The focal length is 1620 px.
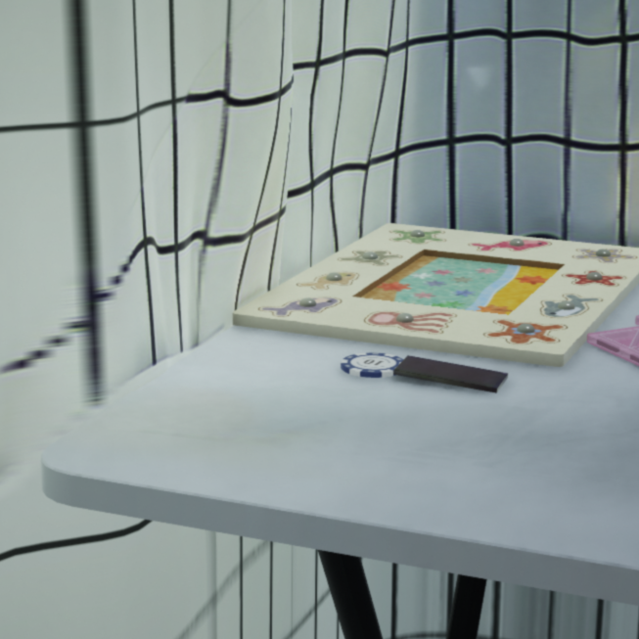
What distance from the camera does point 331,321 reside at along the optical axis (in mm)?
1046

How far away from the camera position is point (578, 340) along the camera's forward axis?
39.99 inches

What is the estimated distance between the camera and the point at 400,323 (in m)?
1.04

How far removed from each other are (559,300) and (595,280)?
0.07m

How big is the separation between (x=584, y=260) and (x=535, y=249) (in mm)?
48

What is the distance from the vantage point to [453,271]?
1.19 metres

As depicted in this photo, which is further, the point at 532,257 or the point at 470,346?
the point at 532,257

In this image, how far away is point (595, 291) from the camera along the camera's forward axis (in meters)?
1.12

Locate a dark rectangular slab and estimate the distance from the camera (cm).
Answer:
[479, 383], 94.1 cm

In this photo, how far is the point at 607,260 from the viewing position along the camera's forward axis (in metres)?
1.21

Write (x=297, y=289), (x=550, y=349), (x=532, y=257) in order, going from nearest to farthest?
(x=550, y=349) → (x=297, y=289) → (x=532, y=257)

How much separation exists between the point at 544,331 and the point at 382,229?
0.983 ft

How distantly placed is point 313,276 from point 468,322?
15.3 cm

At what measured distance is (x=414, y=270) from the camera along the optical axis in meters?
1.20

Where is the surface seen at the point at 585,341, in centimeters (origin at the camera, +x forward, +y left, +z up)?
(103.4, -17.0, -1.4)

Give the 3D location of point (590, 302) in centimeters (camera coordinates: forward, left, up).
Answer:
(109.4, -18.4, 1.1)

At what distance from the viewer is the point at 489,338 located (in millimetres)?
1013

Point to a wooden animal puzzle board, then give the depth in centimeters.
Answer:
(387, 288), 114.6 centimeters

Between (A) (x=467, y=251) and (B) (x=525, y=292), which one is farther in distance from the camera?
(A) (x=467, y=251)
